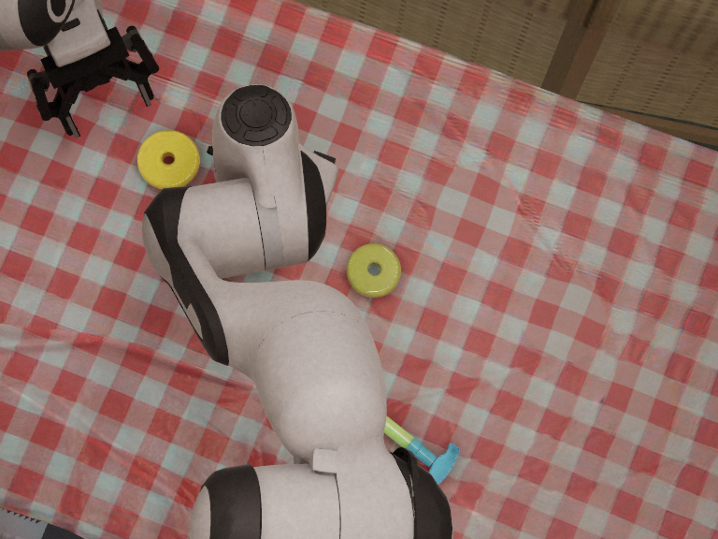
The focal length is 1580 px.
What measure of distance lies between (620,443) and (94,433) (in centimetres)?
62.8

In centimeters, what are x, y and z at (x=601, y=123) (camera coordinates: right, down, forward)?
(30.8, -18.5, 200.3)

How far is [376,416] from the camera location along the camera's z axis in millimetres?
1290

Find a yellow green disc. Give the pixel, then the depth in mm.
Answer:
(394, 267), 1920 mm

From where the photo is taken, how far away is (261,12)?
6.579 feet

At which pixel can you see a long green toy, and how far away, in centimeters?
[438, 471], 185.7 centimeters

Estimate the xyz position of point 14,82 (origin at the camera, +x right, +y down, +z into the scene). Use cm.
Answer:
(-42.8, -23.2, 195.9)

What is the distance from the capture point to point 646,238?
1.97 meters

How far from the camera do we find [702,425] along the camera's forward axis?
1.92 meters

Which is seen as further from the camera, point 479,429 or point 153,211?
point 479,429

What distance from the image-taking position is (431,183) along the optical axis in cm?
196.8

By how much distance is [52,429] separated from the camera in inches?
72.98

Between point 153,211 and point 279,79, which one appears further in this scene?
point 279,79

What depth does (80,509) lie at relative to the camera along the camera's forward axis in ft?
6.01

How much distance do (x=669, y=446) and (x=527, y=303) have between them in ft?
0.80

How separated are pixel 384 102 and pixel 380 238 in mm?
177

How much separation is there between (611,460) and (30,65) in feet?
2.84

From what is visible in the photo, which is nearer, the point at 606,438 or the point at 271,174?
the point at 271,174

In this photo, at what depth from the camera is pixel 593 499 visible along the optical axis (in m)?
1.88
